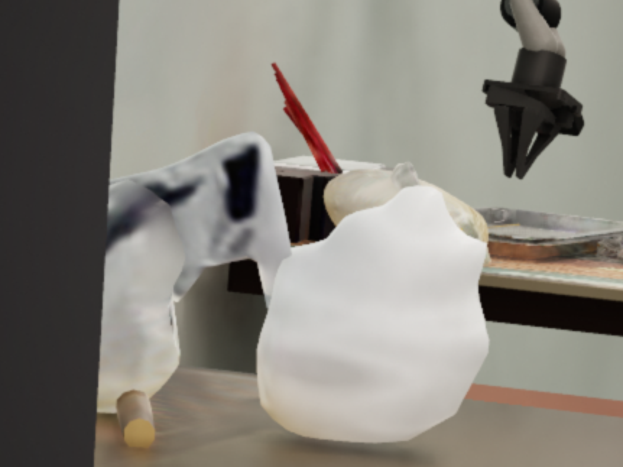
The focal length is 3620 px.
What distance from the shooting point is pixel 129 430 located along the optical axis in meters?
2.408

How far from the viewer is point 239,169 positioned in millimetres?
2449

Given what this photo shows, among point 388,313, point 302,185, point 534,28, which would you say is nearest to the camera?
point 388,313

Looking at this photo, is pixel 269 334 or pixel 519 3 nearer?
pixel 269 334

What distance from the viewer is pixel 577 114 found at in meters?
4.118

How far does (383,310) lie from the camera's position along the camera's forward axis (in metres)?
2.405

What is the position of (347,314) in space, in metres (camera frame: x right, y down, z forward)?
(0.024, 0.054, 2.413)

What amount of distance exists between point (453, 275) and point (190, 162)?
8.02 inches

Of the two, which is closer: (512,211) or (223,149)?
(223,149)

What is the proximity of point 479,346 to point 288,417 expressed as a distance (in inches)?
5.66

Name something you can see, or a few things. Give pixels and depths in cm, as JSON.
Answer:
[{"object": "tray", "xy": [544, 249], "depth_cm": 387.1}, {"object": "white bag", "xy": [375, 321], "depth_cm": 240.7}]

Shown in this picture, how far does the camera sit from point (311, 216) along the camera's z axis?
388.0 centimetres

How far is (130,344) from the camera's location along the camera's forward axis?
2.503 metres

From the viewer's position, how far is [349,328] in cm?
241.4

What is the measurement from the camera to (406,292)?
2.403 metres

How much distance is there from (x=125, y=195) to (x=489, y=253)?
143.0cm

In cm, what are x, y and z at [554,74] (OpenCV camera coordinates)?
(27.6, -18.1, 410.6)
